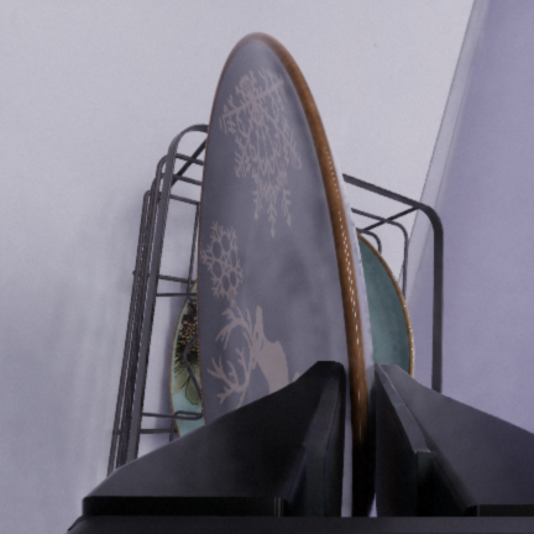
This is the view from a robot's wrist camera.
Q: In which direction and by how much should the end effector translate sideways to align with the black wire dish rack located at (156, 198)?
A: Something like 4.7 inches left.
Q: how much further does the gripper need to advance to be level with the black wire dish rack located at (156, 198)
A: The black wire dish rack located at (156, 198): 8.6 inches.
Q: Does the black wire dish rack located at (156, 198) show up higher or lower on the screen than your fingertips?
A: The black wire dish rack located at (156, 198) is higher in the 2D image.
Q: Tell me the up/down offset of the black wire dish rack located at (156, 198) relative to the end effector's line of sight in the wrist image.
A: Looks like 3.1 inches up.
